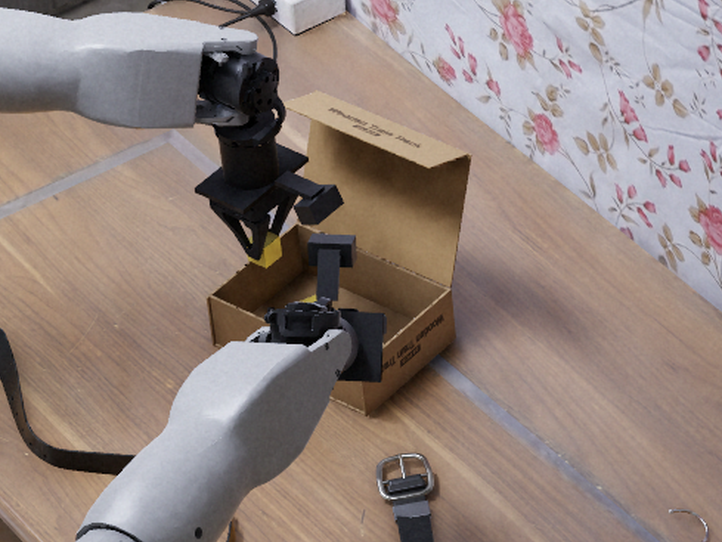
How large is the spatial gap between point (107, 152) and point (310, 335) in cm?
88.5

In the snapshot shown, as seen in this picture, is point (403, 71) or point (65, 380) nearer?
point (65, 380)

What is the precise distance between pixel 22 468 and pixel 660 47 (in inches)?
30.17

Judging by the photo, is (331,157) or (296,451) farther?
(331,157)

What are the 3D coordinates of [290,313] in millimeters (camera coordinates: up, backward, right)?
(-39, -3951, -64)

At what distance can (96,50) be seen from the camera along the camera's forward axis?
425.4cm

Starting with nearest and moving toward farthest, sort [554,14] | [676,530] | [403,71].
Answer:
[676,530]
[554,14]
[403,71]

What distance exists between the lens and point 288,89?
483.9 centimetres

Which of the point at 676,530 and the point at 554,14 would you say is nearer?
the point at 676,530

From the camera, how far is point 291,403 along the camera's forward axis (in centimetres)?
389.1

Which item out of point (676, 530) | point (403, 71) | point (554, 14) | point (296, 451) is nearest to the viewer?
point (296, 451)

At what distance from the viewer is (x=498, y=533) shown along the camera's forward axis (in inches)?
167.12

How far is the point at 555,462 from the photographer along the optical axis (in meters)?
4.318

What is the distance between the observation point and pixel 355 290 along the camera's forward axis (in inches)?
178.82

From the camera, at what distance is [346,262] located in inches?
160.99

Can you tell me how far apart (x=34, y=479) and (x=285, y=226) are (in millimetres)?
453

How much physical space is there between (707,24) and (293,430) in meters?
0.679

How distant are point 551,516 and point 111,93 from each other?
0.595 meters

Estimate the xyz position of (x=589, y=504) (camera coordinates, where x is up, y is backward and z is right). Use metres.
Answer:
(-0.228, -4.266, 0.223)

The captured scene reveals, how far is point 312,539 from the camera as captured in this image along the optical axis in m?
4.262

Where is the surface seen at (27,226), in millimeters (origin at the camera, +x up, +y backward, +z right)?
(48, -4688, -358)

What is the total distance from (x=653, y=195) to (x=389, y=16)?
0.479m

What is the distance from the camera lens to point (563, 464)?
4.315 m
